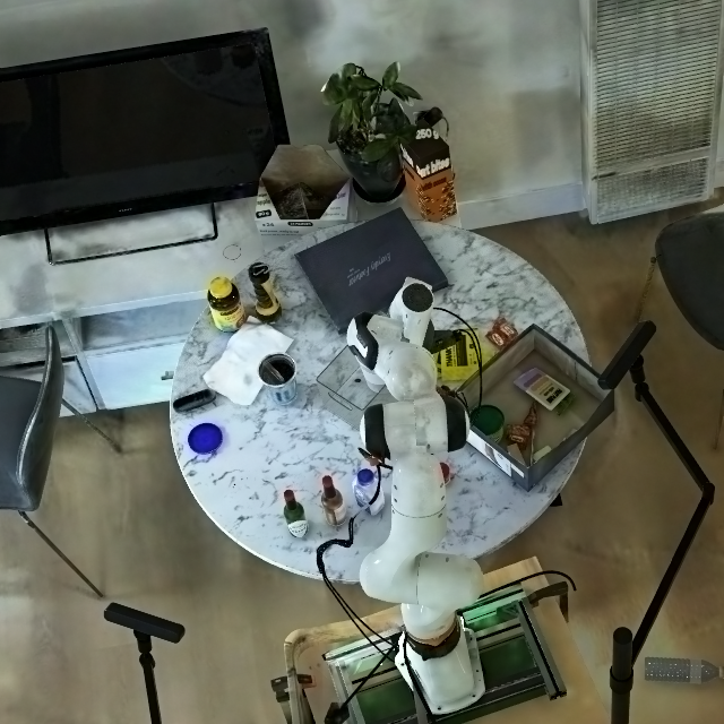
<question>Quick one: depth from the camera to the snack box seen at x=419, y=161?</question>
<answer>about 4.78 m</answer>
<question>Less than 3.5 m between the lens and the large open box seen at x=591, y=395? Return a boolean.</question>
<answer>false</answer>
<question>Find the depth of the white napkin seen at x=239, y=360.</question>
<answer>about 4.67 m</answer>
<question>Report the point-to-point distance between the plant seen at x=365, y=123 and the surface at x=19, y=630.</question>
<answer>about 1.70 m</answer>
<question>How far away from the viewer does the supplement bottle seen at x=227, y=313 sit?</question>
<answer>about 4.64 m</answer>
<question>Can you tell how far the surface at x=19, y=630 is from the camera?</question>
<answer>about 5.15 m</answer>
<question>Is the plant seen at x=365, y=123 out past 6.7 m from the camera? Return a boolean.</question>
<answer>false</answer>
